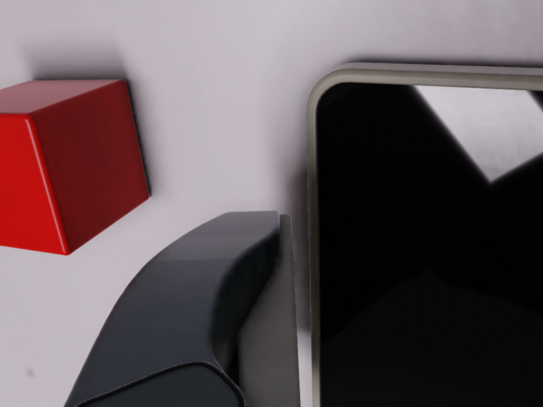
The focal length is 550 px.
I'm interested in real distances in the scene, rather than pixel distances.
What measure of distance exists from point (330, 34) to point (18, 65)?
0.108 meters

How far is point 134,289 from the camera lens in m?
0.090

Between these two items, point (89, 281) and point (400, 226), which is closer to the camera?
point (400, 226)

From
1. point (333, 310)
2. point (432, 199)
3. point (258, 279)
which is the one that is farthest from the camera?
point (333, 310)

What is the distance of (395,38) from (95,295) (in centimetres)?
15.0

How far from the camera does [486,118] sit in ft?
0.397

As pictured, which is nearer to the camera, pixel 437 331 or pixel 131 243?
pixel 437 331

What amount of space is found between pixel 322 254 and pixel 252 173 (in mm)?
32

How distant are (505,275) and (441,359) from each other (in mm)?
32

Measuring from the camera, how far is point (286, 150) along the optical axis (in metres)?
0.156

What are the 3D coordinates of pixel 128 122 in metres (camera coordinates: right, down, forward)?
(-0.044, -0.025, 0.168)

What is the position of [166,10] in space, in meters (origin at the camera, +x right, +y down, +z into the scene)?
(-0.029, -0.053, 0.153)

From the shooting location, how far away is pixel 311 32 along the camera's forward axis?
0.139 metres

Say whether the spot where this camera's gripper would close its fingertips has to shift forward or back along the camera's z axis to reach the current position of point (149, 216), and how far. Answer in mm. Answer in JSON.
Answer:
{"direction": "forward", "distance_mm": 35}

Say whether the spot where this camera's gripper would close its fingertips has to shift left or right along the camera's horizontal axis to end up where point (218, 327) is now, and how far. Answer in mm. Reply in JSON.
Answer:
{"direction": "left", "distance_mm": 28}

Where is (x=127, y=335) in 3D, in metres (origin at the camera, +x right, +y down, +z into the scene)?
(-0.020, 0.019, 0.078)

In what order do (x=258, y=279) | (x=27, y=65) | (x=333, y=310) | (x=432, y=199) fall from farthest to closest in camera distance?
(x=27, y=65)
(x=333, y=310)
(x=432, y=199)
(x=258, y=279)

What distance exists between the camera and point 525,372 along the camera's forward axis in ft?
0.469

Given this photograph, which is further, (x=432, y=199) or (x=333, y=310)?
(x=333, y=310)

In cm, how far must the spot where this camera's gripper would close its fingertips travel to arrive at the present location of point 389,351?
2.0

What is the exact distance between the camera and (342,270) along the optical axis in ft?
0.499

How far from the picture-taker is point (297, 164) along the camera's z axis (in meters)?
0.156

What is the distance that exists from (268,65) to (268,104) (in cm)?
1.0

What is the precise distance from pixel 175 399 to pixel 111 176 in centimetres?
10.8

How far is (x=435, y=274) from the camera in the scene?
142 mm

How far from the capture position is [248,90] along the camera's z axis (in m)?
0.153

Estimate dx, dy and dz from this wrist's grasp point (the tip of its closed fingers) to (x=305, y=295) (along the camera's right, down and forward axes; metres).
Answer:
(-0.009, 0.000, 0.023)
